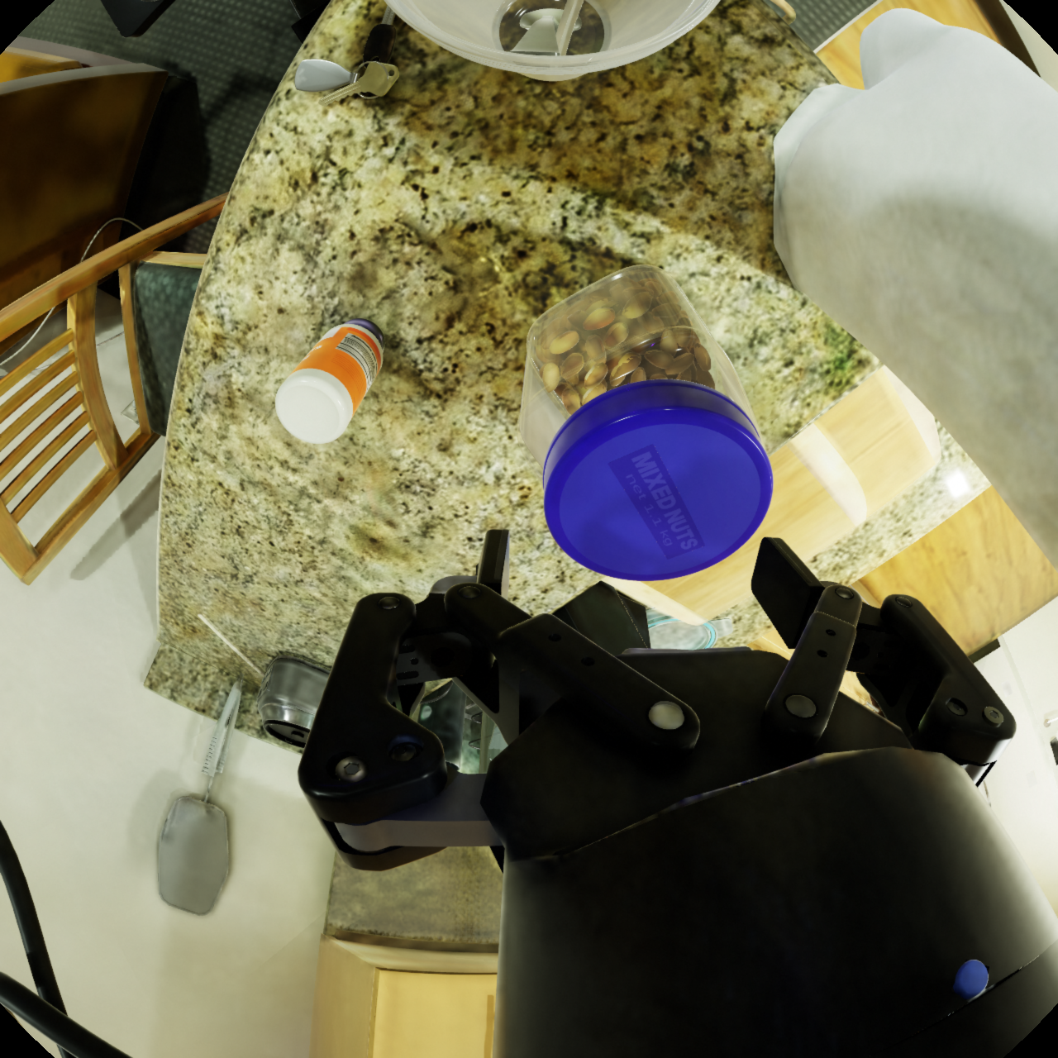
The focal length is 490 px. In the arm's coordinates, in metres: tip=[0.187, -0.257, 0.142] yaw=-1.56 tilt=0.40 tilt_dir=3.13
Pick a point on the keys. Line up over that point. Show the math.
Keys: at (378, 38)
Going straight down, the gripper lands at: (619, 459)
Gap right in the picture ≈ -0.138 m
Gap up in the picture ≈ 0.202 m
Picture right, in the arm's axes = (cos(yaw), sin(yaw)) = (cos(-1.56), sin(-1.56)) = (0.011, -1.000)
Picture up, in the arm's axes = (-sin(yaw), cos(yaw)) = (1.000, 0.011)
Move = gap right × picture right + gap up × picture up = -0.138 × (0.011, -1.000) + 0.202 × (1.000, 0.011) = (0.200, 0.140) m
Target = tip + move = (0.187, -0.257) + (0.200, 0.140) = (0.387, -0.117) m
Length of the move = √(0.200² + 0.140²) = 0.244 m
Lined up before moving (within 0.02 m)? 0.244 ≥ 0.02, so no
